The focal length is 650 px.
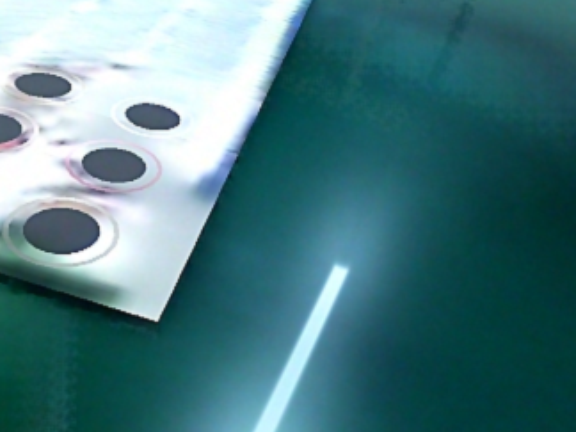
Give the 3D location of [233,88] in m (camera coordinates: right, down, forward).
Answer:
(-0.019, -0.043, 0.219)

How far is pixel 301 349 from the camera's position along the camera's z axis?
0.133 m

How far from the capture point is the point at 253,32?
0.872ft

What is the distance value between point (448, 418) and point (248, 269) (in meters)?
0.052

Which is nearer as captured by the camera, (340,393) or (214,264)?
(340,393)

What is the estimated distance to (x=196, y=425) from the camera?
0.369 ft

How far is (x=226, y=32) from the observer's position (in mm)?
259

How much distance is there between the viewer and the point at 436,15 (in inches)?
14.09

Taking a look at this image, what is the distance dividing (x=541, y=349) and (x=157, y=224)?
9.1 cm

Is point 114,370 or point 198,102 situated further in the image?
point 198,102

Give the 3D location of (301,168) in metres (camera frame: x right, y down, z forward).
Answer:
(0.004, -0.014, 0.191)

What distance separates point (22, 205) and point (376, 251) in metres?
0.086

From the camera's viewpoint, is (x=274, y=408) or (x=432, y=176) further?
(x=432, y=176)

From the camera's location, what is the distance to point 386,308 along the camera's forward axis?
150 millimetres

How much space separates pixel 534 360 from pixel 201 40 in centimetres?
16.5

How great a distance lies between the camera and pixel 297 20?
0.291m

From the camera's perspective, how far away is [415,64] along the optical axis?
0.286m

